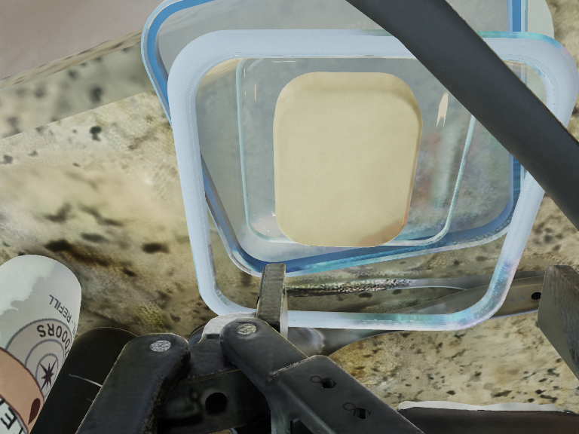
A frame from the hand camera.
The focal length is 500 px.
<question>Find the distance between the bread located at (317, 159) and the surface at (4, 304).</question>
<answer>7.6 inches</answer>
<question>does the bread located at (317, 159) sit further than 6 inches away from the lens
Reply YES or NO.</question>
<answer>YES</answer>
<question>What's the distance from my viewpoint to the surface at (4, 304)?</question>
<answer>11.1 inches</answer>
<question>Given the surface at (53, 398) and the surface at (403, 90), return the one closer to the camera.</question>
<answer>the surface at (403, 90)</answer>
